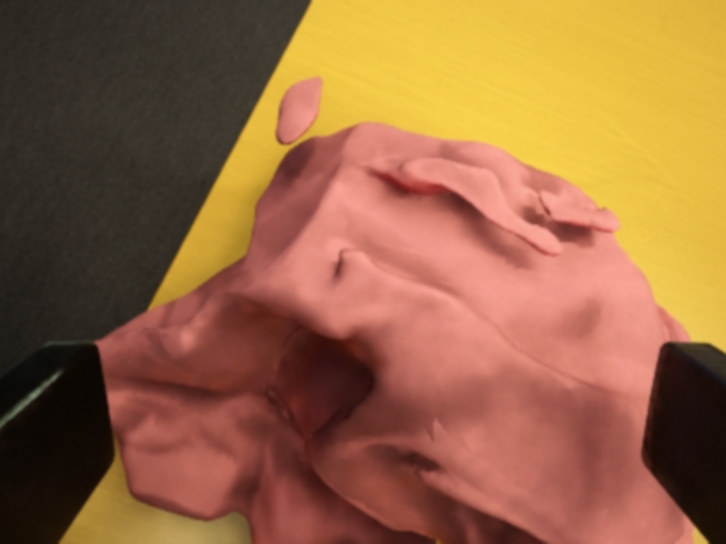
**Question:** What's the range from the camera to the spot at pixel (347, 55) (inches)?
**Answer:** Maybe 10.9 in.

**Question:** I'd like to know which is nearer the camera: the spot at pixel (130, 92) or the spot at pixel (45, 264).
**Answer:** The spot at pixel (45, 264) is closer.

**Question:** how far is it the spot at pixel (130, 92) to the spot at pixel (349, 395)
(in inches)
**Answer:** Estimated: 45.9 in.

**Question:** What's the range from the camera to the spot at pixel (519, 317) (inches)?
**Answer:** 3.8 in from the camera.

**Question:** Does the spot at pixel (522, 39) appear deeper in the image than the spot at pixel (72, 131)?
**Answer:** no

**Question:** Depth of the spot at pixel (349, 395) from the viewer (inches)?
**Answer:** It's about 4.5 in away.

**Question:** distance from the spot at pixel (45, 264) to the spot at pixel (522, 39) (inches)?
**Answer:** My estimate is 36.3 in.

